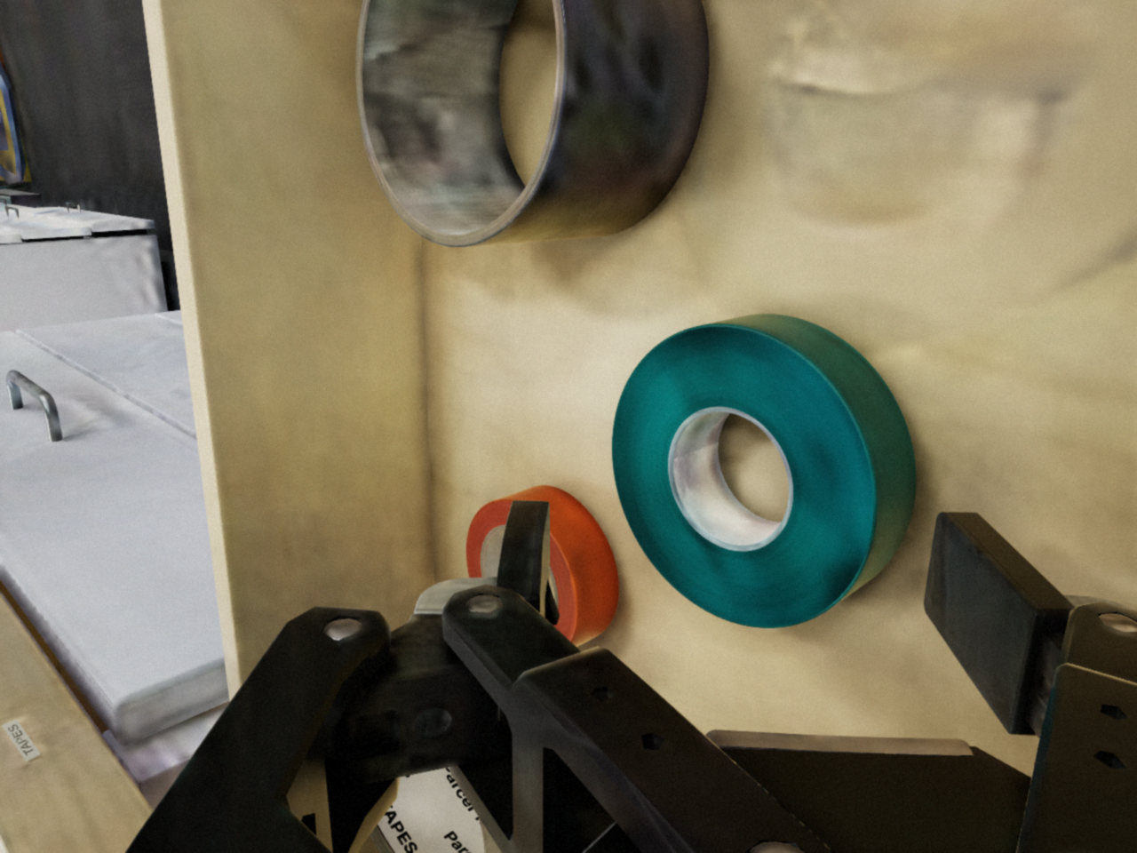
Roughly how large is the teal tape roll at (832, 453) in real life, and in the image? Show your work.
Physical size ≈ 7.0 cm
Edges: (675, 333), (849, 595)
Size in the image = √((849 − 675)² + (595 − 333)²) = 315 px
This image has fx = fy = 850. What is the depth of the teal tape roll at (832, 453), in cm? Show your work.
Distance = focal length × physical size ÷ size in the image = 850 × 7.0 ÷ 315 = 18.9 cm
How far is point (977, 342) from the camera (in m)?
0.172
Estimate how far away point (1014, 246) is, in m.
0.164
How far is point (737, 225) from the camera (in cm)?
20.7
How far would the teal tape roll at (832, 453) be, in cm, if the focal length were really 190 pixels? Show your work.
Distance = focal length × physical size ÷ size in the image = 190 × 7.0 ÷ 315 = 4.2 cm
